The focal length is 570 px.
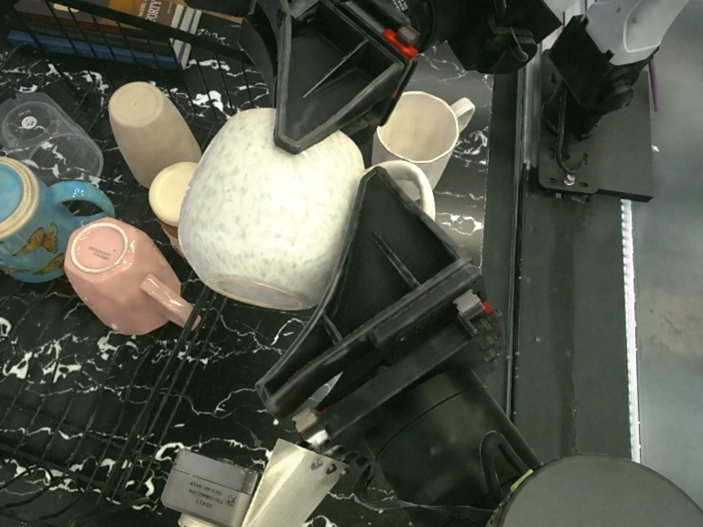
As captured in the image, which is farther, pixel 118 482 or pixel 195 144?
pixel 195 144

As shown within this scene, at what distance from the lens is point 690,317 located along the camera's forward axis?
24.83 inches

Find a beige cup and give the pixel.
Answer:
[137,119]

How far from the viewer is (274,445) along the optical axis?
1.868 ft

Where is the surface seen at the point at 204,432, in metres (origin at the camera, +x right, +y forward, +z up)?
(-0.146, 0.571, -0.168)

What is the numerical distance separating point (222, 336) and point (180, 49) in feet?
1.204

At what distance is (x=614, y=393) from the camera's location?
594 mm

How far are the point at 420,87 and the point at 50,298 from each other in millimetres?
499

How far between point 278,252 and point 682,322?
0.545 meters

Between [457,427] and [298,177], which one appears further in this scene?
[298,177]

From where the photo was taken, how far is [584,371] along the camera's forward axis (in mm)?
604

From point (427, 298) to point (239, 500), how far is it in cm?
10.8

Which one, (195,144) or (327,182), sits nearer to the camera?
(327,182)

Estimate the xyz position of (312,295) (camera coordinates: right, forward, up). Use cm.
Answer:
(-1.9, 28.5, -1.6)

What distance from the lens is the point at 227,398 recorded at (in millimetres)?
583

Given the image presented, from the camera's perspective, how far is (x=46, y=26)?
692 mm

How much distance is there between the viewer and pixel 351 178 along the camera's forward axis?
0.287 metres

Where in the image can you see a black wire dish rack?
(197, 309)

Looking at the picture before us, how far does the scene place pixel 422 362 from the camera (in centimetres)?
22.2
